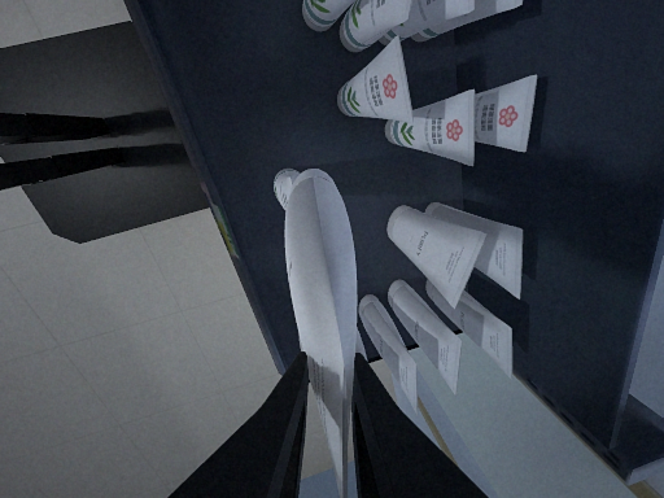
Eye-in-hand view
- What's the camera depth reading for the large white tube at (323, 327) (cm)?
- ~7.0 cm.
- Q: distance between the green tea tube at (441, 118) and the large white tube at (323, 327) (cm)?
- ~26.0 cm.
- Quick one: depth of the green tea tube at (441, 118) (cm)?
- ~26.9 cm.
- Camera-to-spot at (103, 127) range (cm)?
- ~96.8 cm.
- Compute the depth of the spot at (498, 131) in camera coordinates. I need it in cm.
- ~27.7 cm.
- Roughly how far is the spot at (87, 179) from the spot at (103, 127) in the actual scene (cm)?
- ~19.9 cm.
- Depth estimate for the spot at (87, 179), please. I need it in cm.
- ~104.0 cm.
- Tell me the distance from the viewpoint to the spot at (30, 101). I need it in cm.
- ~93.2 cm.
